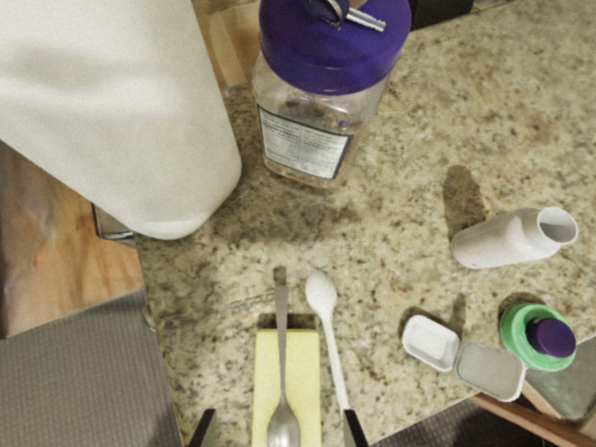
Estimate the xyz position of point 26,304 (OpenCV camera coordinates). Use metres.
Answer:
(-1.366, 0.412, 1.124)

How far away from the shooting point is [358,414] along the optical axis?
10.09 inches

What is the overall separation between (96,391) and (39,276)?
2.155ft

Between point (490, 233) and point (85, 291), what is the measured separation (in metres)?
1.604

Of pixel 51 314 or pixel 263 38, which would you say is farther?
pixel 51 314

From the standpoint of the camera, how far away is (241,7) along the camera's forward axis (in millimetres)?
563

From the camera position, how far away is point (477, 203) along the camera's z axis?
34.2 centimetres

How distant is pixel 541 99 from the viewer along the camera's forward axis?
1.320 feet

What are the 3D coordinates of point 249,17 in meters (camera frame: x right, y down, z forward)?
(-0.111, -0.452, 0.554)

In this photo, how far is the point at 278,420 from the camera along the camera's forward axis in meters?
0.226

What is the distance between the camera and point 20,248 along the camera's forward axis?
1206 millimetres

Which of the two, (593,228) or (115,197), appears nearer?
(115,197)

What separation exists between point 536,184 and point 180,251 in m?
0.486

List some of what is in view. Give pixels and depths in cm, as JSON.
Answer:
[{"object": "yellow sponge", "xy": [302, 352], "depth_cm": 25.2}, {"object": "white spoon", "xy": [320, 283], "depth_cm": 28.6}, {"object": "white bottle", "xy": [515, 228], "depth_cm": 23.8}, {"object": "clear jar", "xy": [327, 130], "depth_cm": 22.3}]

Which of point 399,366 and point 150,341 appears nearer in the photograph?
point 399,366

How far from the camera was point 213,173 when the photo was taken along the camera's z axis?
26.2cm

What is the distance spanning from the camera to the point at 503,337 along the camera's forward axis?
0.286m

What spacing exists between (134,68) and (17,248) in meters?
1.784
